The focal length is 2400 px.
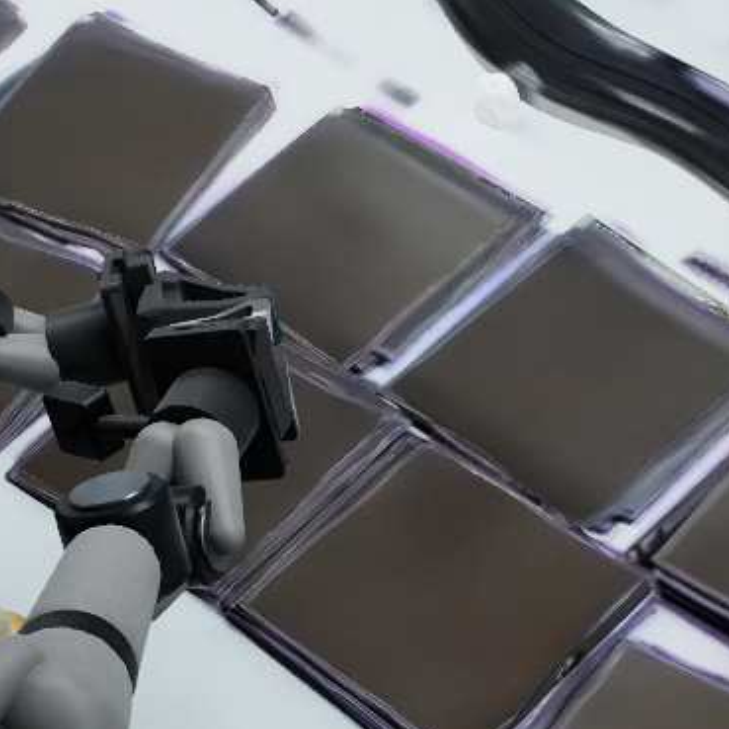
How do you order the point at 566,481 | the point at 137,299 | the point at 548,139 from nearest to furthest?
the point at 137,299 → the point at 566,481 → the point at 548,139

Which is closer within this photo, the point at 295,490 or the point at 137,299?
the point at 137,299

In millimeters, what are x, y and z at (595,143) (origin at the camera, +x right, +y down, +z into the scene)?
(191, -183, 1991)

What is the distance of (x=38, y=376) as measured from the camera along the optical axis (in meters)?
1.557

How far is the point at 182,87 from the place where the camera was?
2.055m

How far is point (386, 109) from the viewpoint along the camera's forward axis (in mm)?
2034

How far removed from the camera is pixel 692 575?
1.683 metres

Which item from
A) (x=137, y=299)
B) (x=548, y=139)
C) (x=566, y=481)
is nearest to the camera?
(x=137, y=299)

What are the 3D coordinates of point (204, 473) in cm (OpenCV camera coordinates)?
(-9.0, 6.1, 135.1)

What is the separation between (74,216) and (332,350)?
26.4cm

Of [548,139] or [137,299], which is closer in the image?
[137,299]

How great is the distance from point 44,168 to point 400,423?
40.9cm

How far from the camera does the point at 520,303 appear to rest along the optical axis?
1869mm

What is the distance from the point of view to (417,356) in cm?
185.1

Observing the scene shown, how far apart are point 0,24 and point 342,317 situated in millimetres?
475

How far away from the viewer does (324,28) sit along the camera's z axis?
2.105 m

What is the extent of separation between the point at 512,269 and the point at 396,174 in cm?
13.8

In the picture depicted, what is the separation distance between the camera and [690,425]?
1782 millimetres

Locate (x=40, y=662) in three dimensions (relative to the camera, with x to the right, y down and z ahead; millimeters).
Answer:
(-146, 135, 1085)

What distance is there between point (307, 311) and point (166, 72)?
0.308 metres

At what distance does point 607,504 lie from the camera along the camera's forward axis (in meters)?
1.740

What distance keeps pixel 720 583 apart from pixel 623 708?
0.402 ft

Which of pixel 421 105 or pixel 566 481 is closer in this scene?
pixel 566 481
